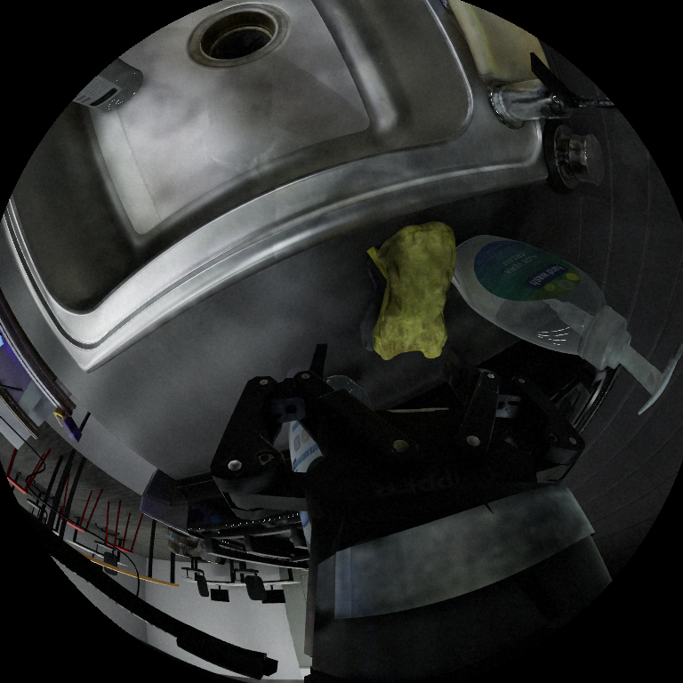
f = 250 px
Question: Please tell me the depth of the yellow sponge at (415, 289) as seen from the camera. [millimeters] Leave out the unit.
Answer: 161

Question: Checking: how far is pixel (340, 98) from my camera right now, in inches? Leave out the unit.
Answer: 7.0

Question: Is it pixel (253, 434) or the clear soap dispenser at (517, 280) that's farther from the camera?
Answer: clear soap dispenser at (517, 280)

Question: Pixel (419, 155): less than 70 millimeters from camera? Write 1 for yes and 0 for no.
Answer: 0

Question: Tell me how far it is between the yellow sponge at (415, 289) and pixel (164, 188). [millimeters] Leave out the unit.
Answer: 276

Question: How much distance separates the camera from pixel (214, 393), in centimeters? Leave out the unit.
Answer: 19.4

